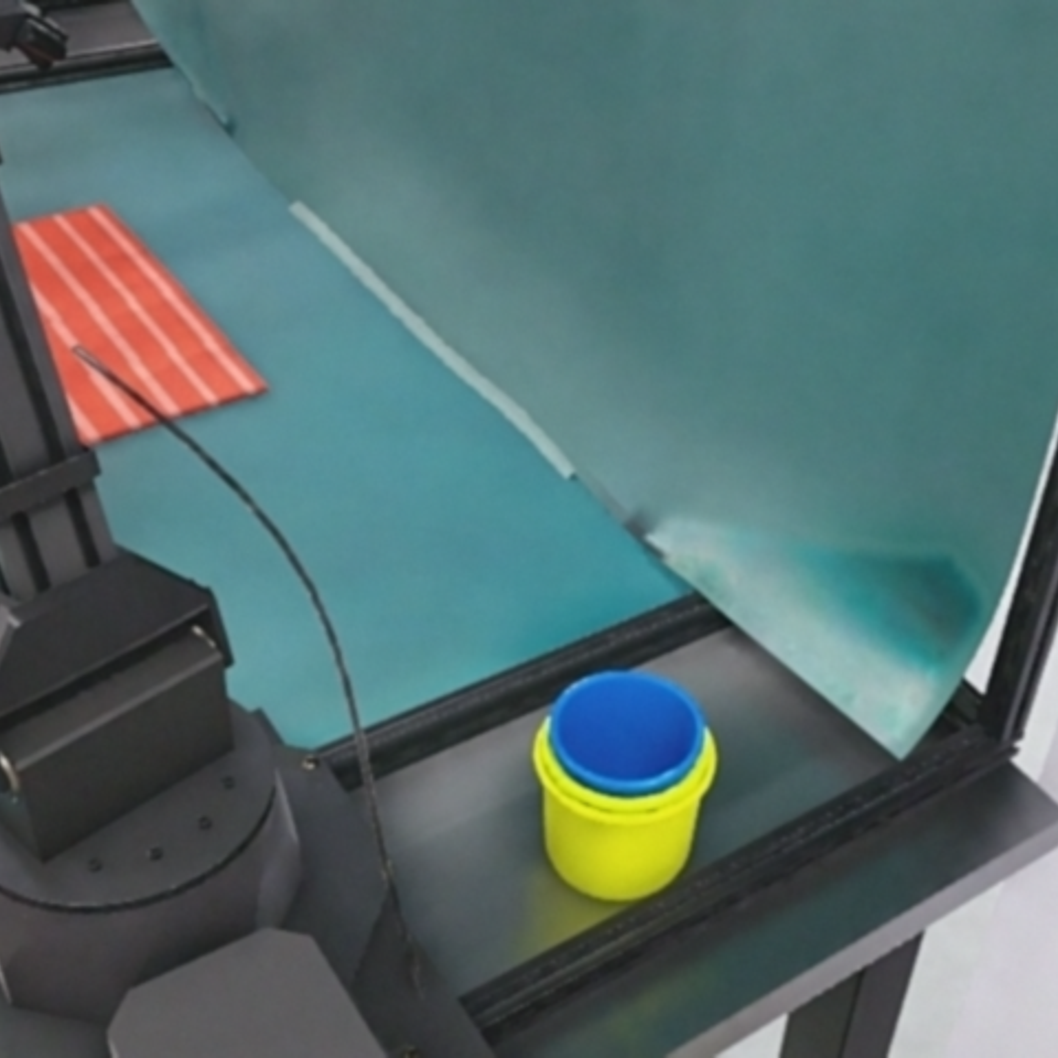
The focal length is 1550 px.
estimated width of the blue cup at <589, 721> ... 7 cm
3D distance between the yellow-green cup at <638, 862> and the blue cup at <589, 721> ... 7 cm
